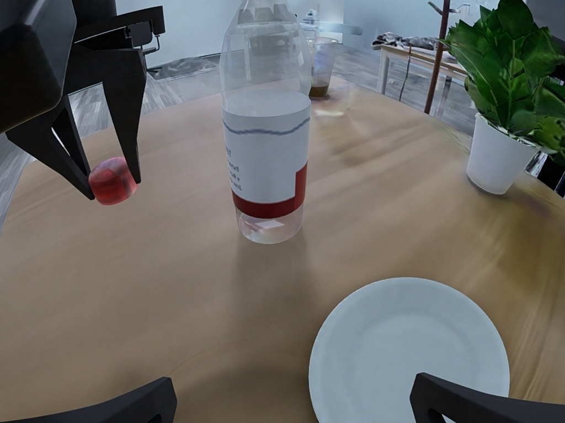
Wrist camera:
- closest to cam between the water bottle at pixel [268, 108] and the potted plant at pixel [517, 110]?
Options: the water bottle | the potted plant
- the water bottle
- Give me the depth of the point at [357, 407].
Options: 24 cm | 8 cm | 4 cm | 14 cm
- 14 cm
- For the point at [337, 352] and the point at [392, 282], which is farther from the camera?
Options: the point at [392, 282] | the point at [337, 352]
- the point at [392, 282]
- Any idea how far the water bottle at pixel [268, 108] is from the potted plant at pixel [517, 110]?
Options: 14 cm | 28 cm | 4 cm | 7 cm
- 28 cm
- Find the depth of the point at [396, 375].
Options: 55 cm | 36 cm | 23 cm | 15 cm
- 15 cm
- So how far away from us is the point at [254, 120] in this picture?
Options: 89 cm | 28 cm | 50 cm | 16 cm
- 16 cm
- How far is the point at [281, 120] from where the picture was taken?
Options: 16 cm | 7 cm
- 16 cm
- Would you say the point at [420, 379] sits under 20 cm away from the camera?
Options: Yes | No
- Yes
